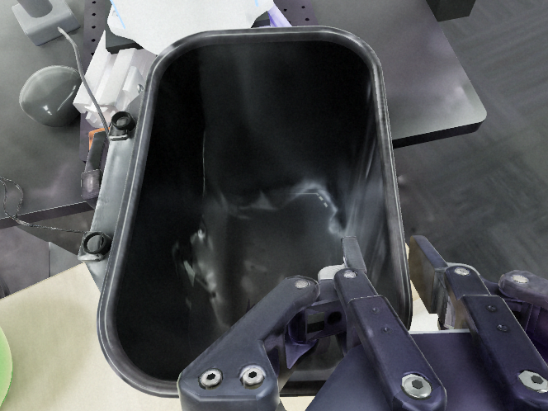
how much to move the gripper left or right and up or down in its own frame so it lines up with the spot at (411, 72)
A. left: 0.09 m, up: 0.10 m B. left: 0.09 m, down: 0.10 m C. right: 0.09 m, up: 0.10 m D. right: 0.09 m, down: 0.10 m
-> C. right: 0.09 m, up: 0.10 m
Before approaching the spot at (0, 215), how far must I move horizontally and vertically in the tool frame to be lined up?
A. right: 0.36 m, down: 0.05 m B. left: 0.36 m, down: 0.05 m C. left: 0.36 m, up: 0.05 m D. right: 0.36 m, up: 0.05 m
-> B. left: 0.36 m, down: 0.05 m
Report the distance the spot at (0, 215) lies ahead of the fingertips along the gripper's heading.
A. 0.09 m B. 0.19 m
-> B. 0.19 m
